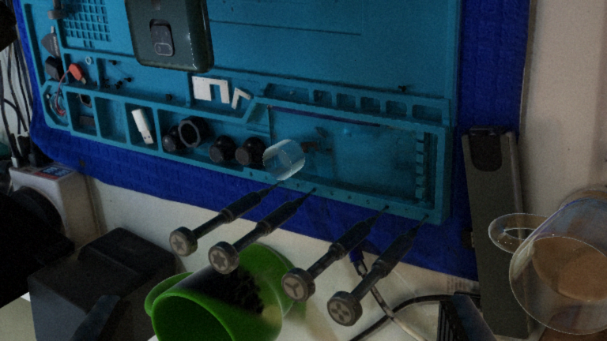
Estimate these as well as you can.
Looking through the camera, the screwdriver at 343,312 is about 365 millimeters away.
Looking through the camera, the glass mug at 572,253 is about 365 millimeters away.
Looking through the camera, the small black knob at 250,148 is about 520 millimeters away.
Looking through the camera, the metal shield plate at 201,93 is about 538 millimeters away.
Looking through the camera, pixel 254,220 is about 563 millimeters away.
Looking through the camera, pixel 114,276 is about 611 millimeters away.
